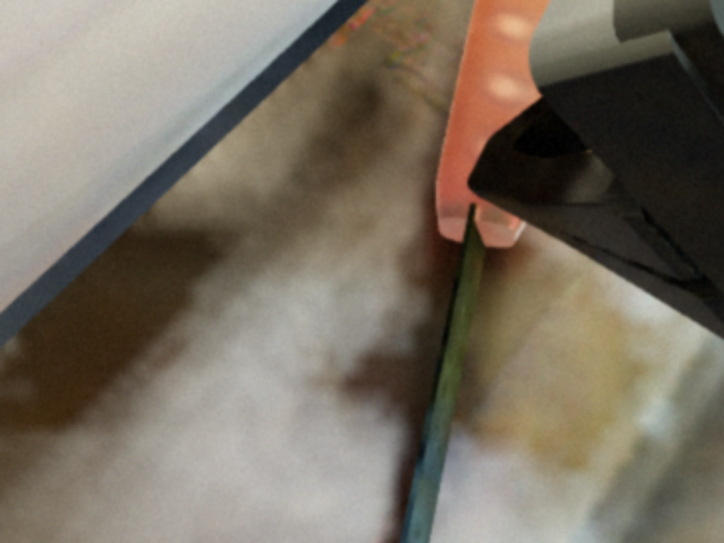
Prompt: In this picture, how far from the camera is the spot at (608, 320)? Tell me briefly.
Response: The spot at (608, 320) sits about 23.5 cm away.

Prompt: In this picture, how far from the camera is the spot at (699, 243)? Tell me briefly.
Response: The spot at (699, 243) sits about 13.0 cm away.

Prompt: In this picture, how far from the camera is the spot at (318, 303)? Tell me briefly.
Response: The spot at (318, 303) sits about 24.3 cm away.

